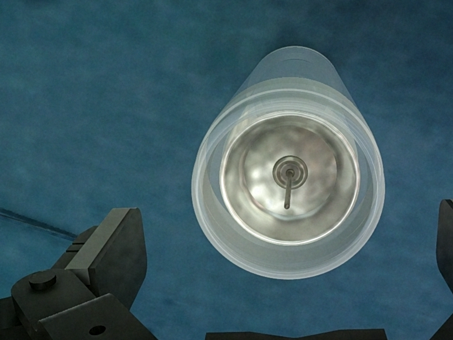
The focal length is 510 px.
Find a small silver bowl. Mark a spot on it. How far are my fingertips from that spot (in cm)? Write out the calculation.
Where the fingertips would meet: pixel (289, 225), depth ~ 15.4 cm
Small silver bowl: pixel (303, 155), depth ~ 17.9 cm
Forward = object depth - fingertip depth = 17.9 - 15.4 = 2.5 cm
Right of the fingertips ~ 0.6 cm
Down from the fingertips ~ -2.2 cm
Distance = sqrt(forward**2 + right**2 + down**2) = sqrt(2.5**2 + 0.6**2 + (-2.2)**2) = 3.4 cm
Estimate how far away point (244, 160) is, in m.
0.181
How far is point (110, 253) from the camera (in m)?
0.121
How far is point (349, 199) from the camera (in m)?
0.173
